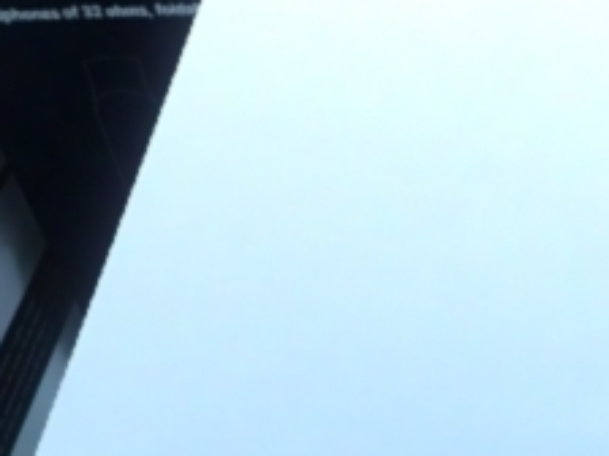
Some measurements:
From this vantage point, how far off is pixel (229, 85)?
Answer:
about 14.5 cm
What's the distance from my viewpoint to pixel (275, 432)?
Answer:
about 10.0 cm
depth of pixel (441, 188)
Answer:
about 12.1 cm
